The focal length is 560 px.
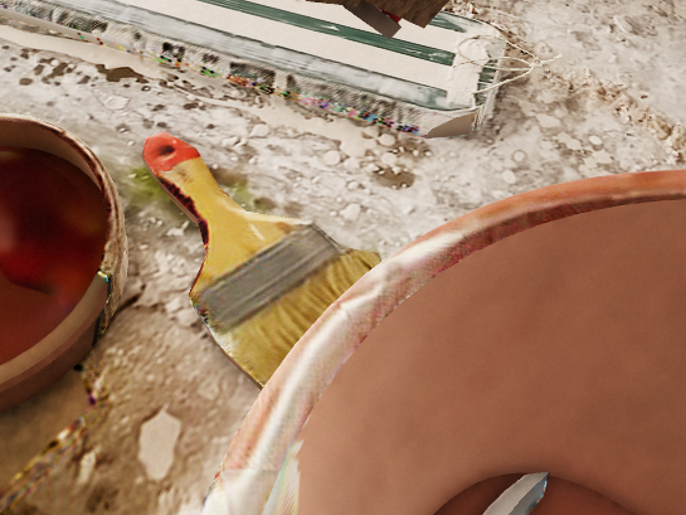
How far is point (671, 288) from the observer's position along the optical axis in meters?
0.196

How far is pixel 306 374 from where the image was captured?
132 millimetres

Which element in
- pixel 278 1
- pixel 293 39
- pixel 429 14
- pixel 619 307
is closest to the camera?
pixel 429 14

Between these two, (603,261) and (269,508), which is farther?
(603,261)

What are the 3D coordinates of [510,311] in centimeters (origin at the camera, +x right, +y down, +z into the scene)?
(5.8, 1.9, 19.5)

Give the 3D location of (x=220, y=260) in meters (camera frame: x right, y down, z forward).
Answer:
(-0.076, 0.002, 0.345)

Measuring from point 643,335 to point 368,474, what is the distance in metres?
0.116

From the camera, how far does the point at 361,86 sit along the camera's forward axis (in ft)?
1.389

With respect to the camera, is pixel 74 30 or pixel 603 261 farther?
pixel 74 30

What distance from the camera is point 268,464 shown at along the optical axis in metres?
0.122

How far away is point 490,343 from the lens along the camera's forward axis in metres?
0.208

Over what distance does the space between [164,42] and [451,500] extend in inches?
15.58

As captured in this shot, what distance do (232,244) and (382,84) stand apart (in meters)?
0.175

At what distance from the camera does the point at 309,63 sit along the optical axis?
43.5cm

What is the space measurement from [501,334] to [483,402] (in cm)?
4.0

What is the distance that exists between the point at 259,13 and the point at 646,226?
392mm

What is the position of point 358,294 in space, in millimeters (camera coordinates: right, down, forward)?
(4, 9, 143)

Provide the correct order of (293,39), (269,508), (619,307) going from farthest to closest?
1. (293,39)
2. (619,307)
3. (269,508)

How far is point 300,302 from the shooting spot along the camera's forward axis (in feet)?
1.079

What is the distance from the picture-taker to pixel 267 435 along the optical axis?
0.409 feet

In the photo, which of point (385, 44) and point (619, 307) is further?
point (385, 44)

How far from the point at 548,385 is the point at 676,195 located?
10.2cm

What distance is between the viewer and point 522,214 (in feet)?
0.523
